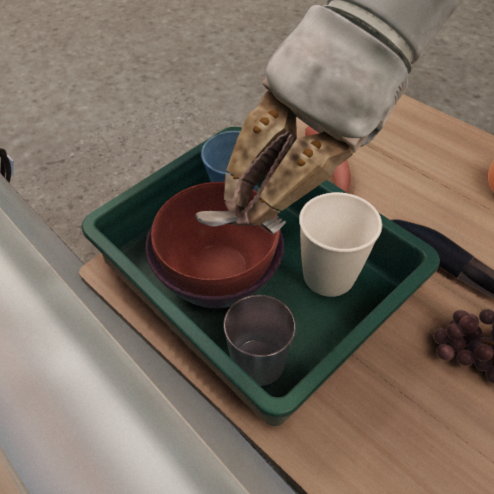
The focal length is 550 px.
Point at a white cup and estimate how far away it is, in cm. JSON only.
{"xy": [339, 243], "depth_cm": 66.6}
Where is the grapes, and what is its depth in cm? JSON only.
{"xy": [464, 322], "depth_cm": 56.6}
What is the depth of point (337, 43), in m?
0.375
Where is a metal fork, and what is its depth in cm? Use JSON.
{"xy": [222, 218], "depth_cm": 39.9}
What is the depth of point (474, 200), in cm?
74.7
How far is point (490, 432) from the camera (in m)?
0.545
